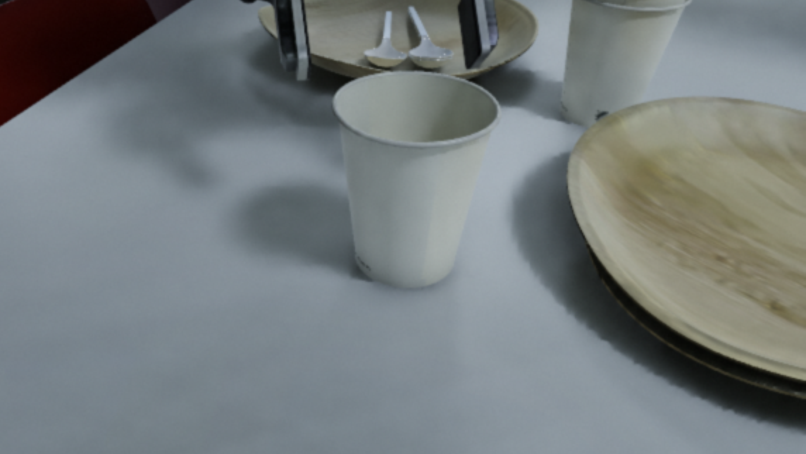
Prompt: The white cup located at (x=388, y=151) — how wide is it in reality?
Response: Maybe 6.4 cm.

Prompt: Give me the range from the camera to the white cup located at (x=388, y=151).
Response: About 27.4 cm.

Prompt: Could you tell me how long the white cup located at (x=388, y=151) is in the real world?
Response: I'd say 10.7 cm.

